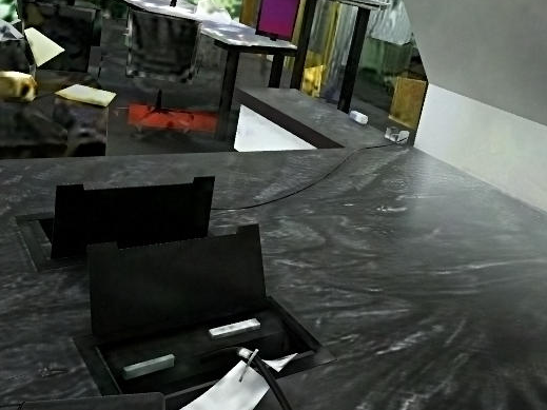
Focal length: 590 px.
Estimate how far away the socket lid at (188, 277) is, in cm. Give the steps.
Physical span: about 19.4 cm
Edges: (89, 290), (263, 268)
Apparent span = sqrt((263 - 89)^2 + (290 - 268)^2) = 175 px
Distance = focal length * physical span / apparent span = 590 * 19.4 / 175 = 65.4 cm
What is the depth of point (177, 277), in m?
0.633
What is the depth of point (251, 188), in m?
1.013
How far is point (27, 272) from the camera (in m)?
0.649
